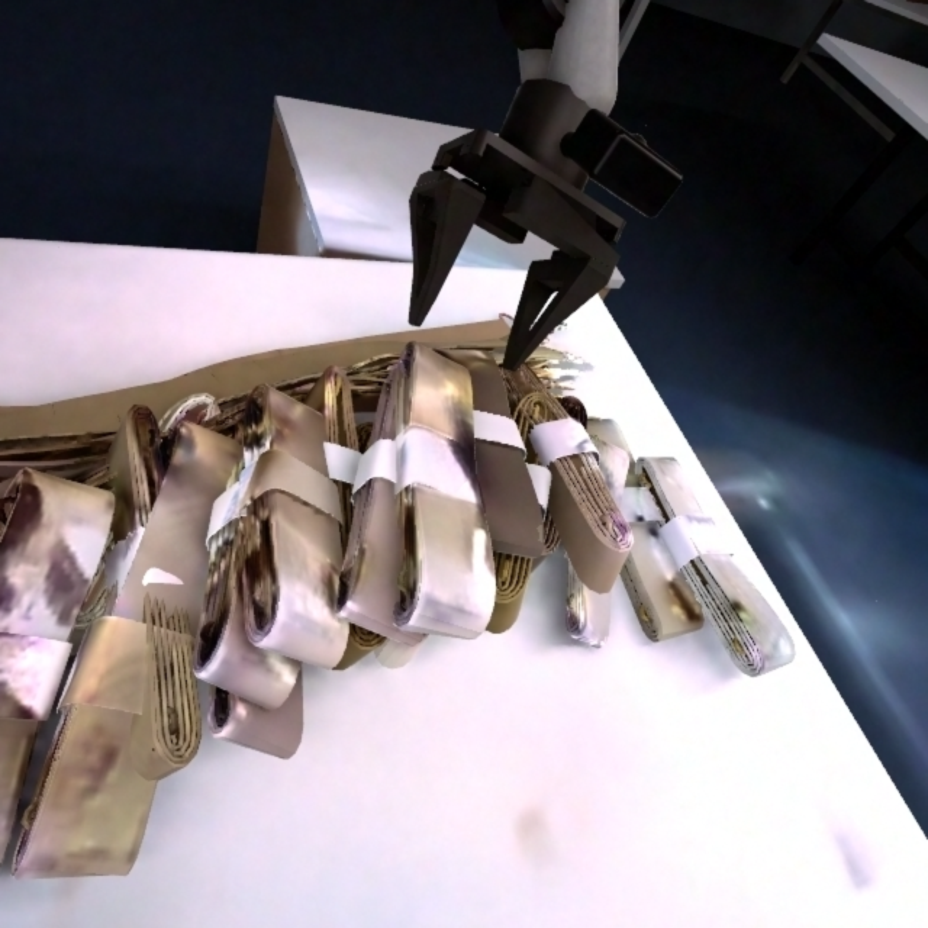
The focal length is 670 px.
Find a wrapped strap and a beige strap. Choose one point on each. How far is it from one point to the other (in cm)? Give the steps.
Wrapped strap: pixel (441, 483), depth ≈ 36.2 cm
Beige strap: pixel (498, 328), depth ≈ 67.0 cm
Offset in the image plane ≈ 15.4 cm
Depth offset = 67.0 - 36.2 = 30.8 cm
Straight-line distance = √(offset in the image plane² + depth offset²) = √(15.4² + 30.8²) = 34.4 cm
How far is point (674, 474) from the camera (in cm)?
58.4
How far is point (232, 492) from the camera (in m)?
0.36
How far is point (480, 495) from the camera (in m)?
0.38
